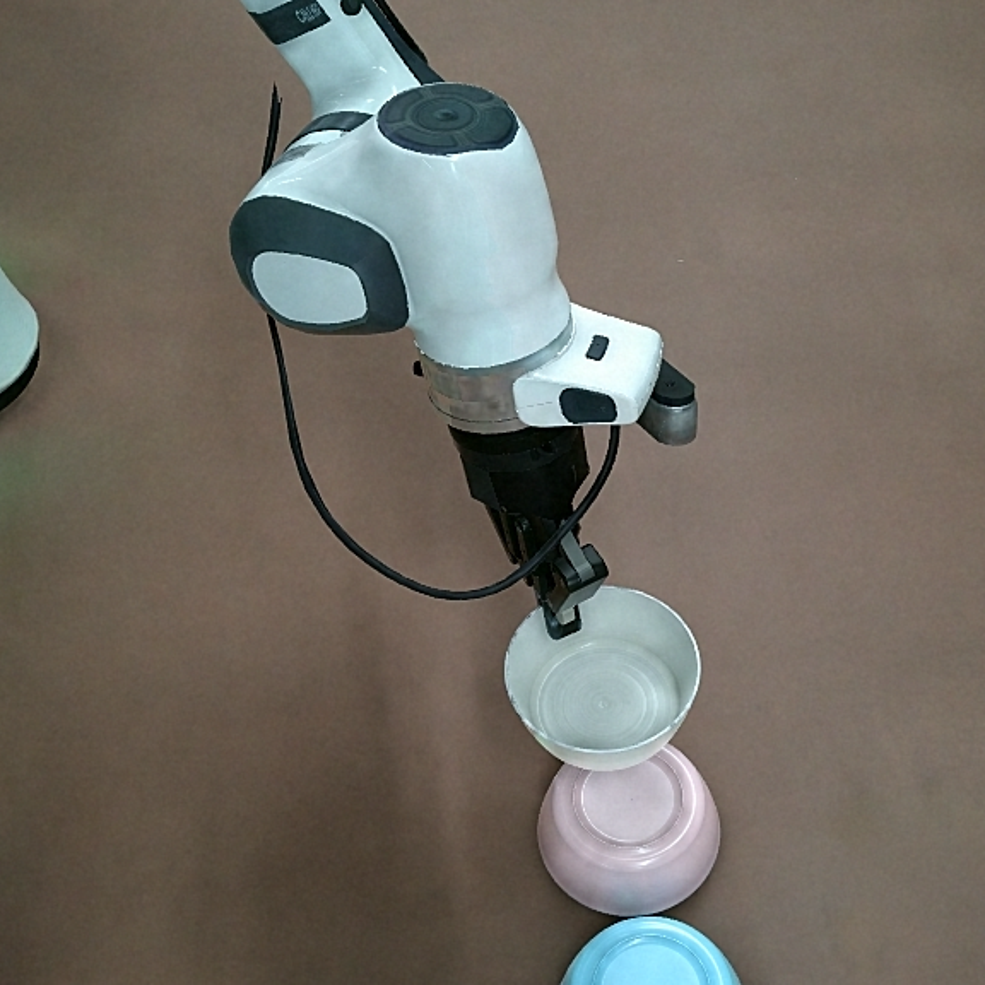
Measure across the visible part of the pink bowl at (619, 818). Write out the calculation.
Actual size: about 11.6 cm
Edge pixels: (540, 851), (718, 818)
Apparent size = sqrt((718 - 540)^2 + (851 - 818)^2) = 181 px
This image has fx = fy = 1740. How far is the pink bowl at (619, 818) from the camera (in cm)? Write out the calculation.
Distance = focal length * actual size / apparent size = 1740 * 11.6 / 181 = 111.5 cm
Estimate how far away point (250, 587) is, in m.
1.266
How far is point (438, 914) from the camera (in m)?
1.110
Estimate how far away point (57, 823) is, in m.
1.162
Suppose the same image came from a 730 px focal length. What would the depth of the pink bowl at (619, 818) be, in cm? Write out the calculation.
Distance = focal length * actual size / apparent size = 730 * 11.6 / 181 = 46.8 cm
